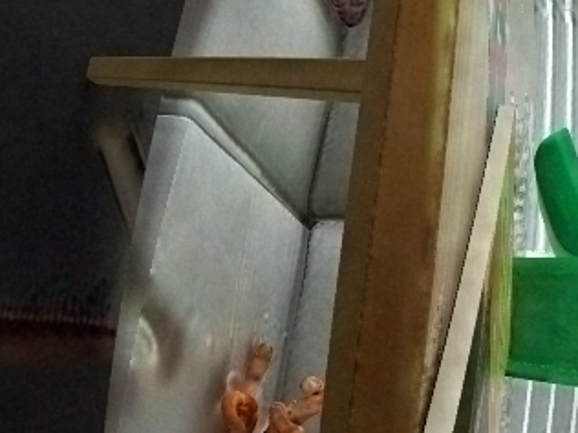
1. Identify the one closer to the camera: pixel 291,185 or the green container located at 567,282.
green container located at 567,282
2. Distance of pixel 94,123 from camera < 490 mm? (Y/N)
N.
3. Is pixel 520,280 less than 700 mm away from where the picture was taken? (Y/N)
Y.
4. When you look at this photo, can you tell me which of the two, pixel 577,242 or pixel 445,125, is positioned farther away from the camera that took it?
pixel 577,242
